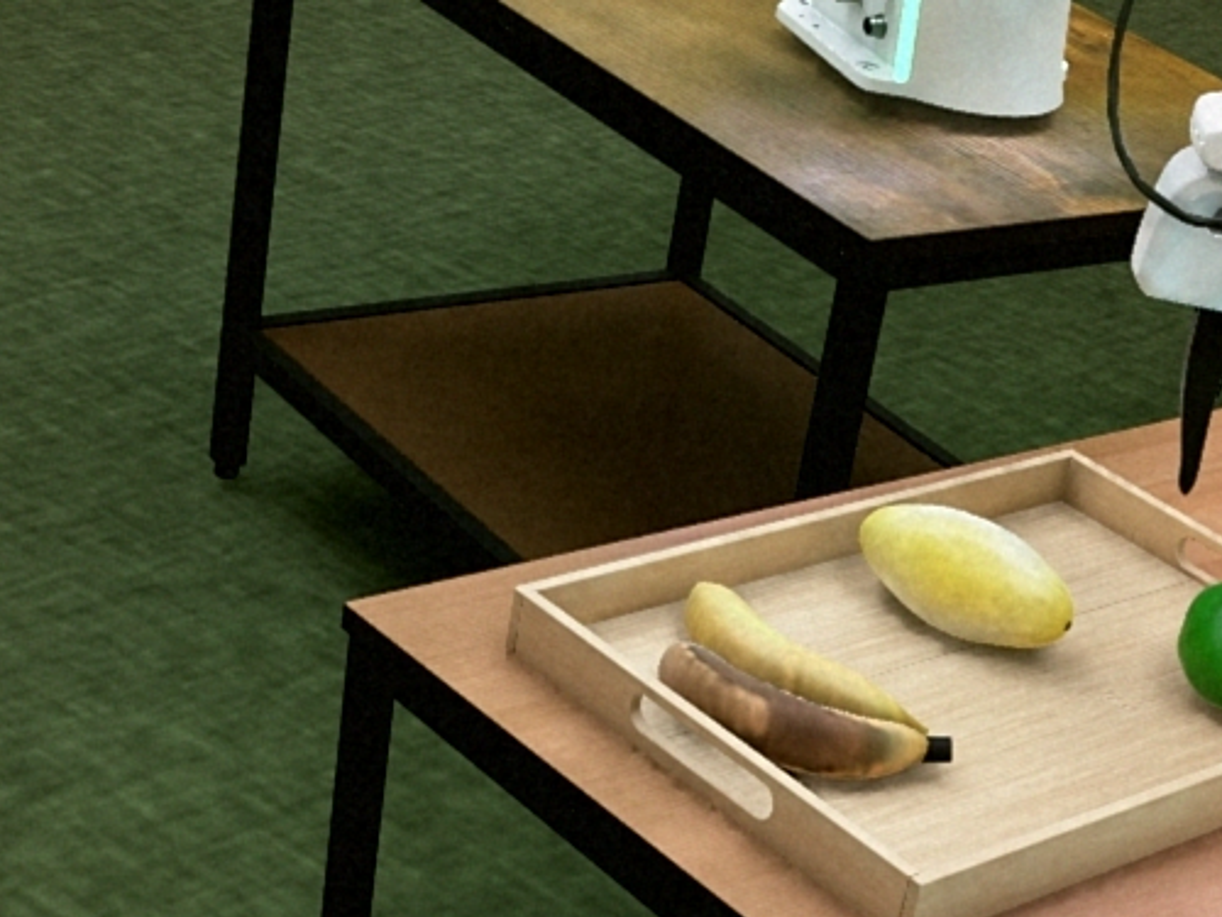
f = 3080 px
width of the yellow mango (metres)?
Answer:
0.06
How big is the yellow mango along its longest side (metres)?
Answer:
0.13
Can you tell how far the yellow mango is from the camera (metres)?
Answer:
1.64
